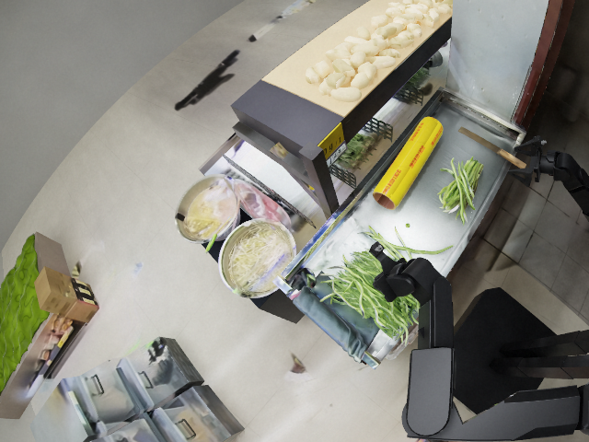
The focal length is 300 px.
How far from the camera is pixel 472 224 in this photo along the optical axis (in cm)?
85.1

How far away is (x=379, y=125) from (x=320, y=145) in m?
0.663

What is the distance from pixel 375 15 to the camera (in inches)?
39.12

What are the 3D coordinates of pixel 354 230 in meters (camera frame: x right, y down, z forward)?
(0.192, 0.031, 0.954)

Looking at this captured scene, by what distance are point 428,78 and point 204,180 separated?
1.316 metres

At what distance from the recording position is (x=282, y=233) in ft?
4.016

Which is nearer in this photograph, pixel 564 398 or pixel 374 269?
pixel 564 398

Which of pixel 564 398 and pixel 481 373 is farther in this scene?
pixel 481 373

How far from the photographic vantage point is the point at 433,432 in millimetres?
390

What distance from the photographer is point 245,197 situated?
1.289 metres

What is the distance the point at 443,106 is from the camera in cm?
106.8

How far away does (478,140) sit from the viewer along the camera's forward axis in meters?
0.956

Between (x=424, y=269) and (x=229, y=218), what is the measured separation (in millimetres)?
946

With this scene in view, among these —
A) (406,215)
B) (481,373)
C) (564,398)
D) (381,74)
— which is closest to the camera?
(564,398)

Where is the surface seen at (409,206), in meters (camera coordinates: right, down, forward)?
(0.371, -0.046, 0.933)

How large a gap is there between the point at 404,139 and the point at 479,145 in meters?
0.300

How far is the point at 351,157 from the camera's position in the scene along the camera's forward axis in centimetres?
133.1
